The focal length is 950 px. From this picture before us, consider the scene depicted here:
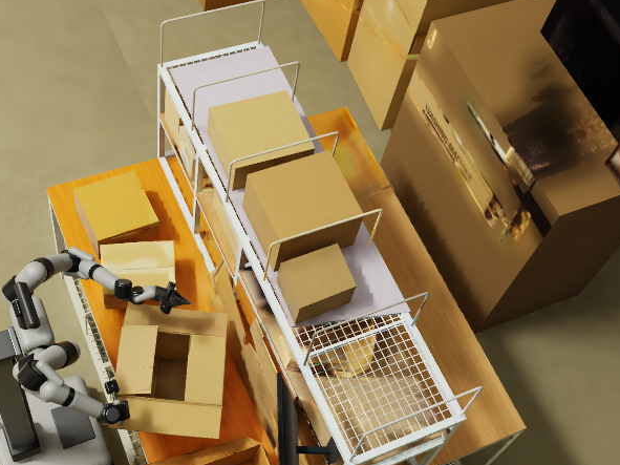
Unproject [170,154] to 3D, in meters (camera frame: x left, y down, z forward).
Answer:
(0.647, -0.360, 4.424)

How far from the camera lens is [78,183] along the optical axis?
14.116 ft

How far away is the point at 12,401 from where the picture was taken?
3743mm

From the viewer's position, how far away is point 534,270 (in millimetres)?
4624

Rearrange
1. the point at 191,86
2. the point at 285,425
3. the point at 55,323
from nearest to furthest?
1. the point at 285,425
2. the point at 191,86
3. the point at 55,323

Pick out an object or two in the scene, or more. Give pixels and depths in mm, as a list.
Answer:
- white metal shelf rack (373,416): 3453 mm
- cardboard box (131,209): 4080 mm
- cardboard carton (324,280): 3323 mm

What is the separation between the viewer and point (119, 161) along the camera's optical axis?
17.635 feet

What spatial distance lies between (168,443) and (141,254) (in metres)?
0.790

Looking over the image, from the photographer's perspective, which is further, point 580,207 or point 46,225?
point 46,225

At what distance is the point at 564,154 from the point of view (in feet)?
14.081

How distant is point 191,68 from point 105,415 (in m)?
1.488

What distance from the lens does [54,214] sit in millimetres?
4413

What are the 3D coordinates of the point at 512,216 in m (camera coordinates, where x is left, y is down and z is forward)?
(-0.949, -0.074, 4.459)

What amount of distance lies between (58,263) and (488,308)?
233.2 centimetres

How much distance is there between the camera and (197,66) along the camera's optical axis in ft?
12.804

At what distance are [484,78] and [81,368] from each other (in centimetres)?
241.1

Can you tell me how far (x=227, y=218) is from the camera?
3762 mm

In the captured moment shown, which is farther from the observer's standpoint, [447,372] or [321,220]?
[447,372]
